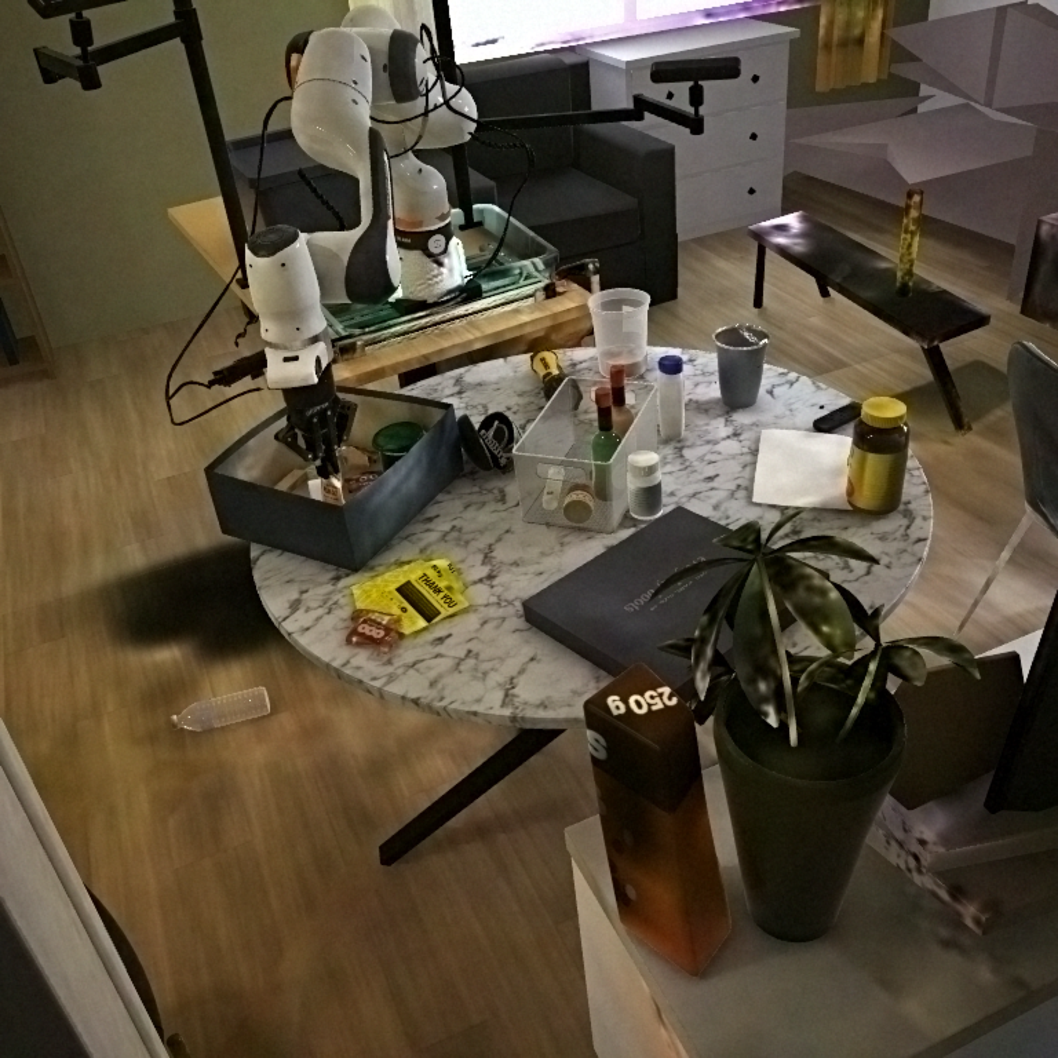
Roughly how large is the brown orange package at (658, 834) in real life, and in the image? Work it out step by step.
Real size: about 33.7 cm
Edge pixels: (628, 668), (684, 970)
Apparent size = sqrt((684 - 628)^2 + (970 - 668)^2) = 307 px
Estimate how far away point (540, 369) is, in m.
1.973
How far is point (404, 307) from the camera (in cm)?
208.5
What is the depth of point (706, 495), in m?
1.647
